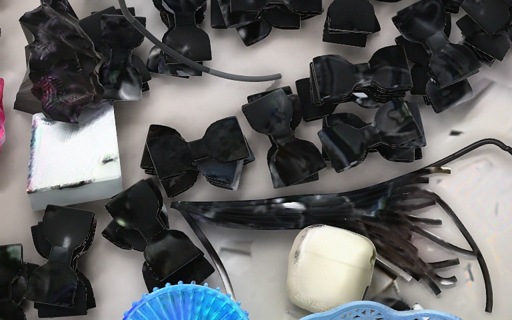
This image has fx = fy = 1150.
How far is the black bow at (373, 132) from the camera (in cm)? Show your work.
Actual size ≈ 6.6 cm
Edges: (326, 153), (413, 116)
Size in pixels = √((413 - 326)² + (153 - 116)²) = 95 px
Distance = focal length × actual size / size in pixels = 1150 × 6.6 / 95 = 79.9 cm
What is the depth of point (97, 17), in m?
0.824
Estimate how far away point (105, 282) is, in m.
0.782
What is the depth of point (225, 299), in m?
0.697
